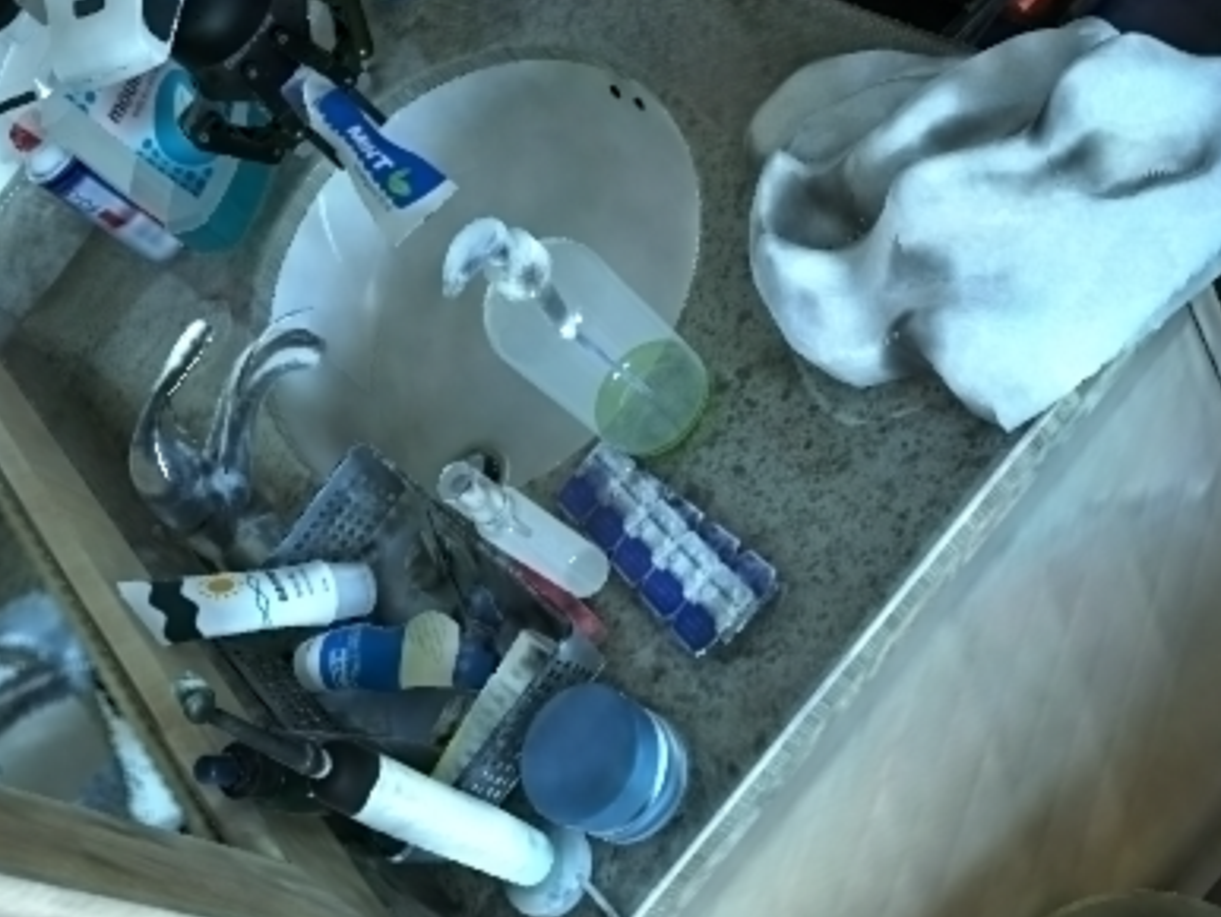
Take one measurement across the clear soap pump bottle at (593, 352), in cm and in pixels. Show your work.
Actual size ≈ 7.0 cm
Edge pixels: (550, 396), (644, 302)
Size in pixels = √((644 - 550)² + (396 - 302)²) = 133 px
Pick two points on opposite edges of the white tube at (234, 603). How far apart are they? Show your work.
Actual size ≈ 13.9 cm
Edge pixels: (139, 614), (375, 587)
Size in pixels = √((375 - 139)² + (614 - 587)²) = 238 px
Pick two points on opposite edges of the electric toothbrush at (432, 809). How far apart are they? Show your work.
Actual size ≈ 2.9 cm
Edge pixels: (417, 843), (444, 784)
Size in pixels = √((444 - 417)² + (843 - 784)²) = 65 px
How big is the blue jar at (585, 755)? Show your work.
Actual size ≈ 8.3 cm
Edge pixels: (525, 735), (683, 788)
Size in pixels = √((683 - 525)² + (788 - 735)²) = 167 px
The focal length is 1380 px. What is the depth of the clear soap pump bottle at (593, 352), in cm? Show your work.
Depth = focal length × actual size / size in pixels = 1380 × 7.0 / 133 = 72.6 cm
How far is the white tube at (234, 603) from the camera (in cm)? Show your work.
Depth = focal length × actual size / size in pixels = 1380 × 13.9 / 238 = 80.6 cm
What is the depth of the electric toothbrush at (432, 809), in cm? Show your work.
Depth = focal length × actual size / size in pixels = 1380 × 2.9 / 65 = 61.6 cm
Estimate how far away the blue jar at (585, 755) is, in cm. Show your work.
Depth = focal length × actual size / size in pixels = 1380 × 8.3 / 167 = 68.6 cm
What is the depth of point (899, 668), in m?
0.774
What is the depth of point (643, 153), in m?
0.993
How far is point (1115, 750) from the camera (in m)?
1.025
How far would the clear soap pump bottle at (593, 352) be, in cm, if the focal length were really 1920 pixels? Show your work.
Depth = focal length × actual size / size in pixels = 1920 × 7.0 / 133 = 101.1 cm
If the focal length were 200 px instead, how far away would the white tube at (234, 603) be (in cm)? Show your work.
Depth = focal length × actual size / size in pixels = 200 × 13.9 / 238 = 11.7 cm
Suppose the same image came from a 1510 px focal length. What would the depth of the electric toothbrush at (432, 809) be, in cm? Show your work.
Depth = focal length × actual size / size in pixels = 1510 × 2.9 / 65 = 67.4 cm
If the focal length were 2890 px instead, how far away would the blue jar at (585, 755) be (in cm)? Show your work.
Depth = focal length × actual size / size in pixels = 2890 × 8.3 / 167 = 143.6 cm
